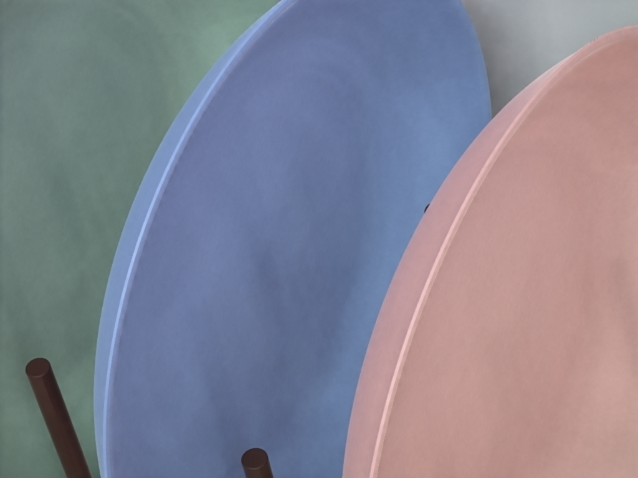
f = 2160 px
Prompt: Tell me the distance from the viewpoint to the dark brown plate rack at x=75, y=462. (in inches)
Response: 25.8 inches

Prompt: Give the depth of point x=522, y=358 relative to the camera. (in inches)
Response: 24.2 inches

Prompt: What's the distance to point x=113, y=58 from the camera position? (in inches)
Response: 26.3 inches

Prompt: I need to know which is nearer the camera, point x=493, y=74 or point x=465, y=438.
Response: point x=465, y=438

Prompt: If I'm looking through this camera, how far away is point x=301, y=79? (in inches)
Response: 24.3 inches

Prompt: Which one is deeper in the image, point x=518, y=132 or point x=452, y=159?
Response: point x=452, y=159

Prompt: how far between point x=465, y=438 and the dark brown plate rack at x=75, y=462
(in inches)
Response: 5.1 inches

